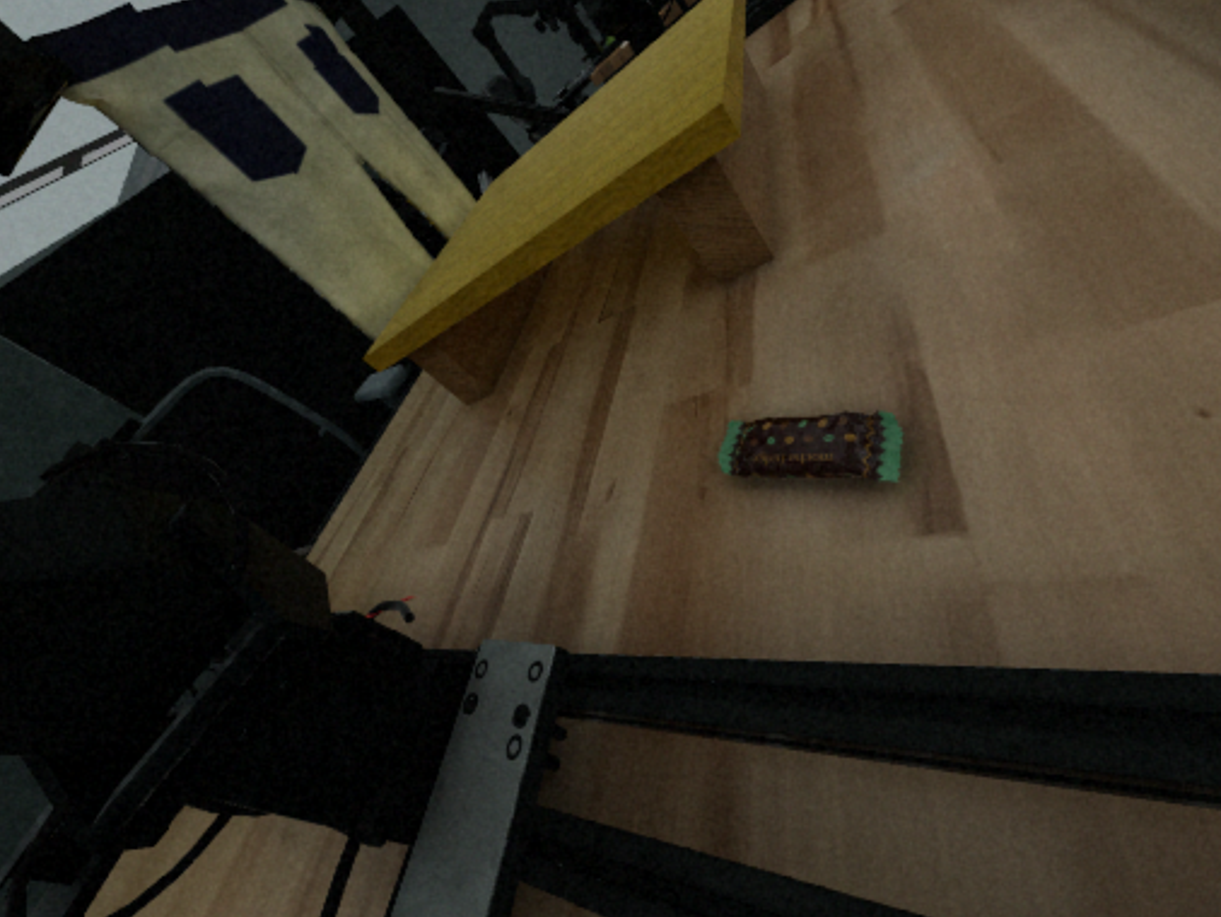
- If you measured the dark brown candy with a tape, what would you get along its longest side? Measure in centimeters.
- 7.4 centimetres
- Which object has the greater depth, the dark brown candy or the yellow wooden platform?
- the yellow wooden platform
